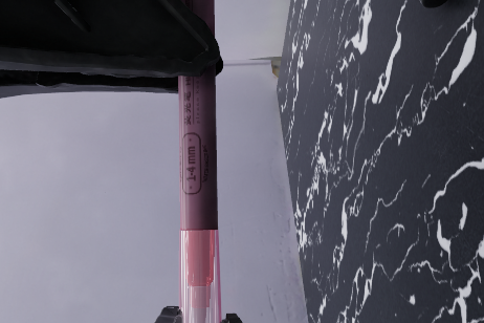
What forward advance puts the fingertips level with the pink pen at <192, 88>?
Around 4.4cm forward.
